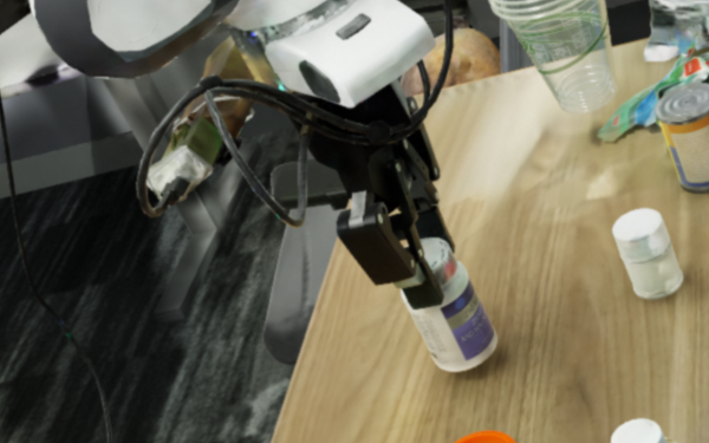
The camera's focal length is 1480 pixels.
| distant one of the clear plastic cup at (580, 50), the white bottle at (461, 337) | the clear plastic cup |
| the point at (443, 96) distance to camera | 132 cm |
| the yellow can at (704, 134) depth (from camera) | 103 cm |
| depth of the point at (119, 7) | 78 cm |
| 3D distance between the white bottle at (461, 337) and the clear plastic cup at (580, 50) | 30 cm |
